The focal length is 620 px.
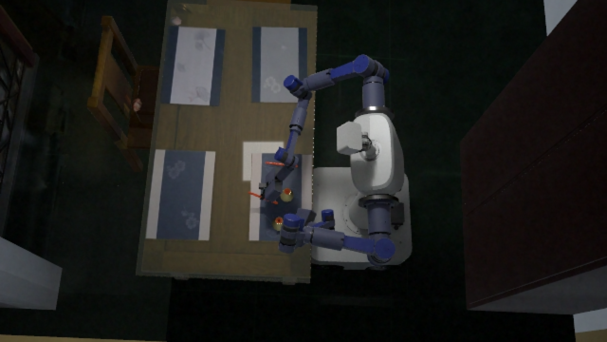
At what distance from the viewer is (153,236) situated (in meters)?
2.98

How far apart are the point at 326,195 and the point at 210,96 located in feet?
2.85

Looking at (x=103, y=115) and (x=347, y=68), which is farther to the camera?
(x=103, y=115)

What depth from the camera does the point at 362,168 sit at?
2494 millimetres

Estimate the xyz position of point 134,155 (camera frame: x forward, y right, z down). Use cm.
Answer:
(360.9, -98.5, -9.1)

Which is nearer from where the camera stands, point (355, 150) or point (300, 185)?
point (355, 150)

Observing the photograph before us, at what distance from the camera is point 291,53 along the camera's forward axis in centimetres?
331.7

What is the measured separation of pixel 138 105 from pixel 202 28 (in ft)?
1.75

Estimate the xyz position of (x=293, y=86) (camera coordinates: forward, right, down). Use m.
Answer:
(2.839, -0.046, -0.384)

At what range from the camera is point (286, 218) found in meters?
2.36

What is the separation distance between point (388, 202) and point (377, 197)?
2.20 inches

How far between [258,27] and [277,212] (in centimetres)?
103.5

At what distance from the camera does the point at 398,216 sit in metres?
3.48

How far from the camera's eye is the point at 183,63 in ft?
10.72

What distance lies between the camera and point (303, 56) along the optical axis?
10.879 ft

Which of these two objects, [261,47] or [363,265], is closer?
[261,47]

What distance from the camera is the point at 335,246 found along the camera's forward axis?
2.38 m
